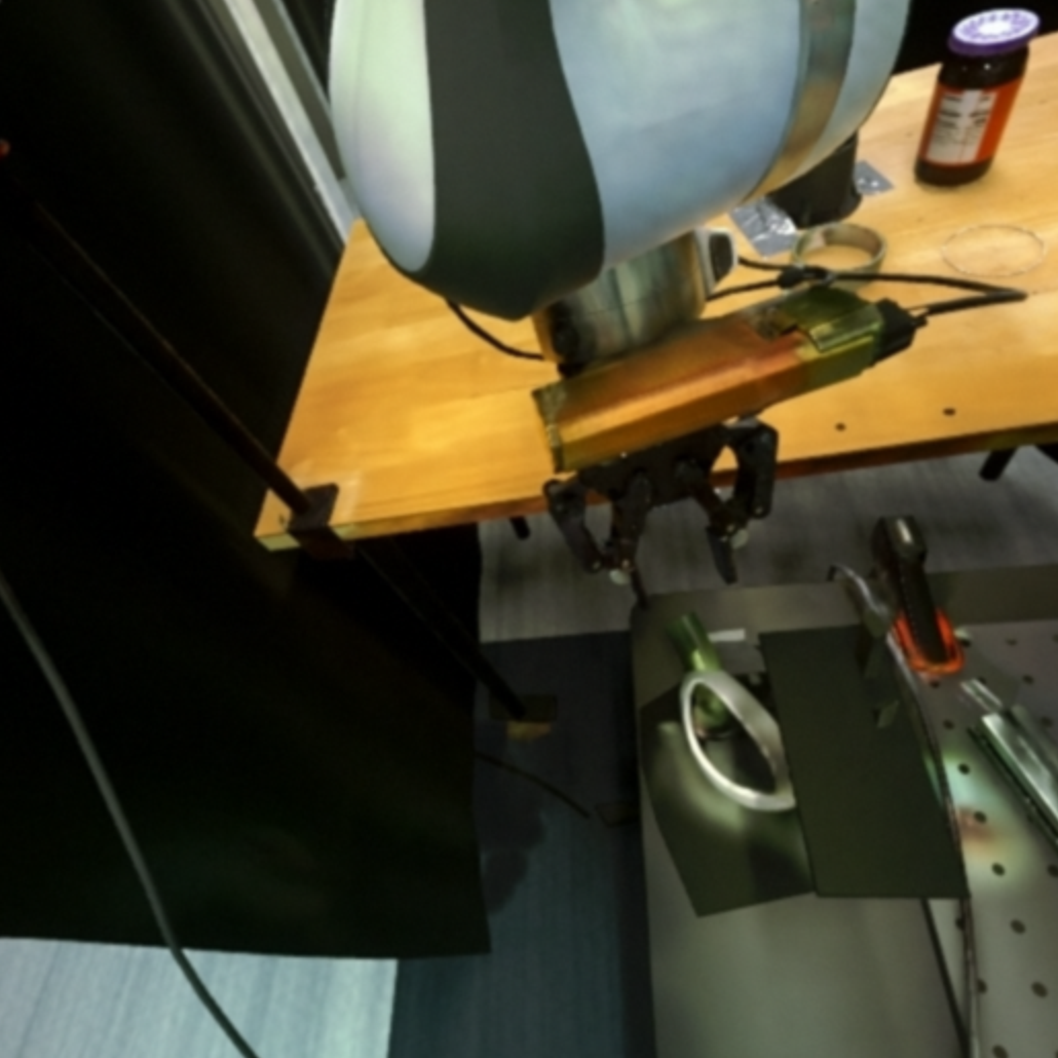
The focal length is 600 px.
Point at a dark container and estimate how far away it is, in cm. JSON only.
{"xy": [946, 140], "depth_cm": 59.8}
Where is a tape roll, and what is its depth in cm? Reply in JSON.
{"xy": [849, 233], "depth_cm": 61.0}
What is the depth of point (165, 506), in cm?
55.8
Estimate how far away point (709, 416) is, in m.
0.238
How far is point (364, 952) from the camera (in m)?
0.688
